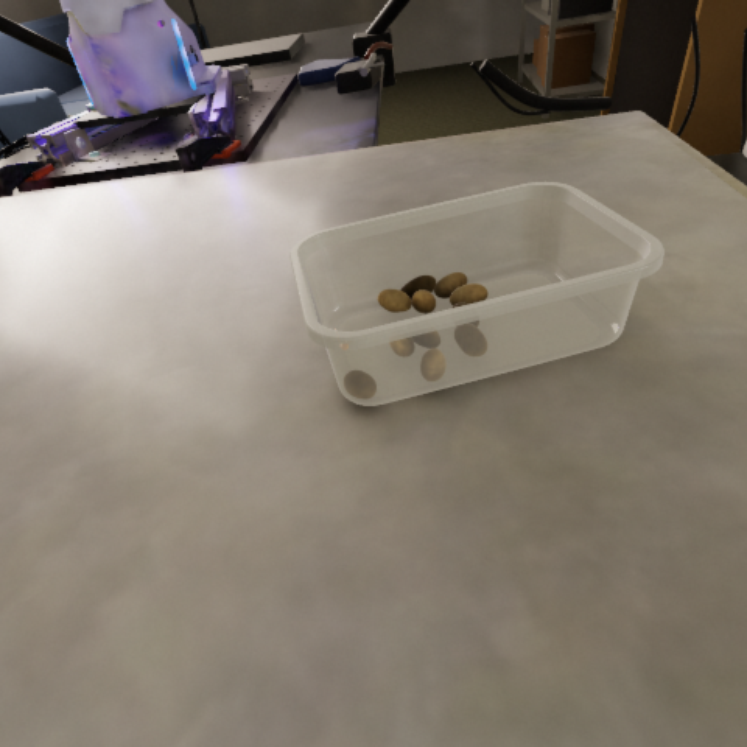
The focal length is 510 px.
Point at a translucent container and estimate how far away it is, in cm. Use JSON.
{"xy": [506, 237], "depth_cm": 28.9}
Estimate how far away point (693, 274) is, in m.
0.274
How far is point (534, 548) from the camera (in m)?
0.170
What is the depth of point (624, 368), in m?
0.228
